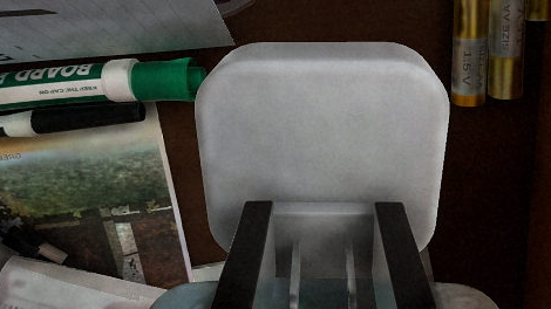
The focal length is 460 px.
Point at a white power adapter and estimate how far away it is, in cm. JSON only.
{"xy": [319, 162], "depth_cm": 11.0}
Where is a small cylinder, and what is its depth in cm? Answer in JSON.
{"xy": [509, 83], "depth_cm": 18.9}
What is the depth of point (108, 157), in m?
0.21
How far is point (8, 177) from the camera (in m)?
0.21
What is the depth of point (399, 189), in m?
0.11
